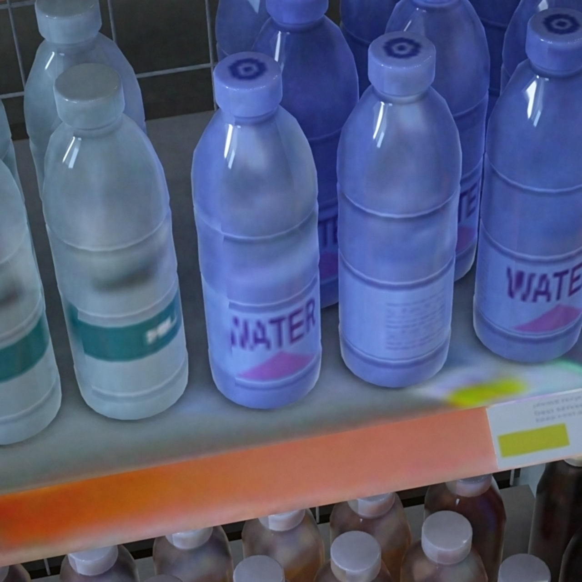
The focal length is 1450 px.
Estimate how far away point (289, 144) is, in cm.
67.9
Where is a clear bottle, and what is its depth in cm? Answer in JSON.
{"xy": [112, 230], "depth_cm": 68.4}
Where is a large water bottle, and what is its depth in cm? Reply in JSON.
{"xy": [404, 338], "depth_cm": 76.2}
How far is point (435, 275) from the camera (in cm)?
74.0
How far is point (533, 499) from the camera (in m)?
1.34
